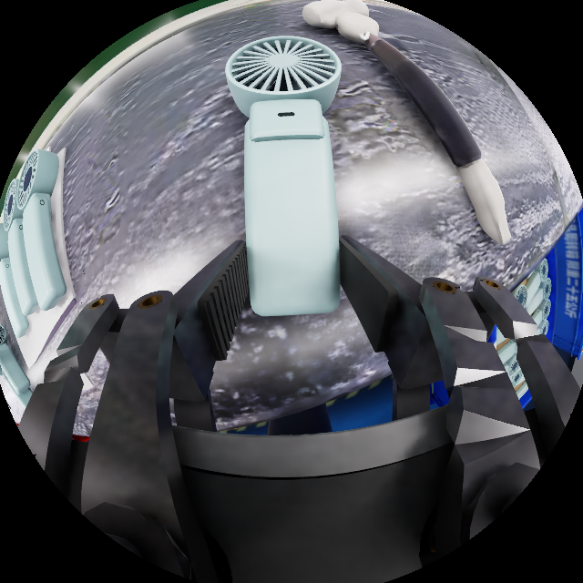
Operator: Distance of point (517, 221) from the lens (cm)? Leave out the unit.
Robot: 11.0
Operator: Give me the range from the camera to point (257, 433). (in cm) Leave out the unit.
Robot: 100.5
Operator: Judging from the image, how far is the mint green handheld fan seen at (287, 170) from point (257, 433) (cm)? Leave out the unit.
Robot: 127.6
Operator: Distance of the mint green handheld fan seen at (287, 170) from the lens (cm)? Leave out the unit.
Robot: 8.5
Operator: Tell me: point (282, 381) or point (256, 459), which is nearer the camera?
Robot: point (256, 459)
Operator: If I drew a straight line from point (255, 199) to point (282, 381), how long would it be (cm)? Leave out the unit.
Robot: 10.8
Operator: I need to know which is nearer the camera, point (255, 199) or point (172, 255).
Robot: point (255, 199)
